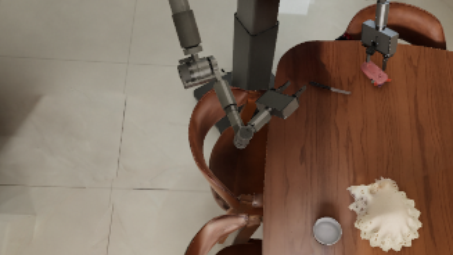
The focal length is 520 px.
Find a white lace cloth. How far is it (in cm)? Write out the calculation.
Position in the image: (396, 222)
Edge pixels: (374, 180), (397, 250)
Apparent size = √((397 - 374)² + (250 - 180)²) = 74 px
Actual size ≈ 28.9 cm
Distance from the camera = focal length × actual size / apparent size = 520 × 28.9 / 74 = 203.1 cm
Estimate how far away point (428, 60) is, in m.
2.382
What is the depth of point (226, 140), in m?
2.420
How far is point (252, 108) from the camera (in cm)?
236.8
